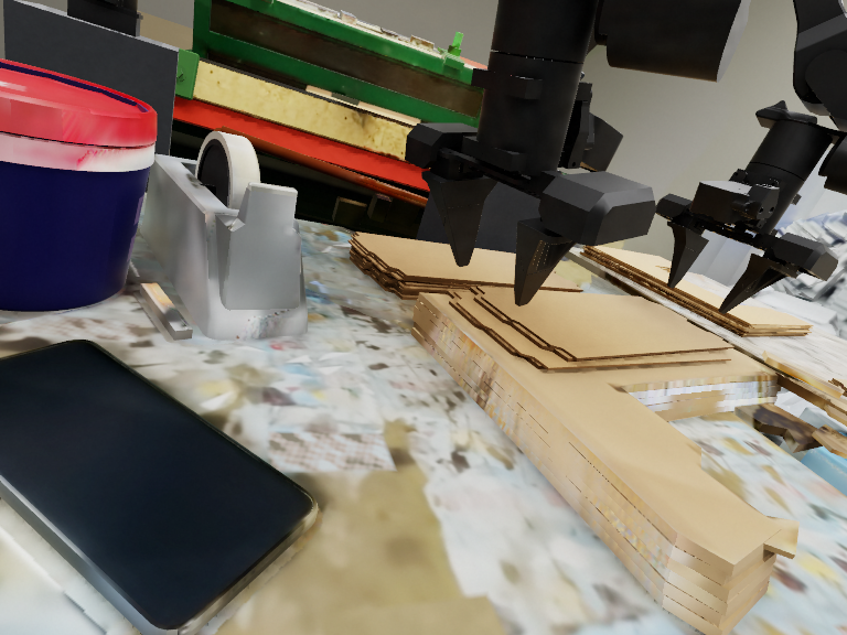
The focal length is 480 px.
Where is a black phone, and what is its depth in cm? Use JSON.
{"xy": [175, 493], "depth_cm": 19.1}
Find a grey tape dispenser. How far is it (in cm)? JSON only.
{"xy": [228, 282], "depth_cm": 30.5}
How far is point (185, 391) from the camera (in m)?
0.257
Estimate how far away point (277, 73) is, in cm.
140.4
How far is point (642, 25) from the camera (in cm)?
23.6
